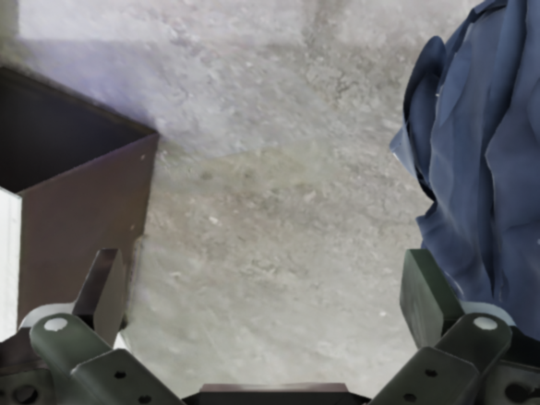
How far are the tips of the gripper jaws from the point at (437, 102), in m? about 0.142 metres
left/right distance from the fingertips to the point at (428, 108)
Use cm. right: 8.8 centimetres
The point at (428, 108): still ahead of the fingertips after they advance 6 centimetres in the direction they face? yep
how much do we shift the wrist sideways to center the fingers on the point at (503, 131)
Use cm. right: 8.1 centimetres
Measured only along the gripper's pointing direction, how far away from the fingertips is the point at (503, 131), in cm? about 2.3 centimetres
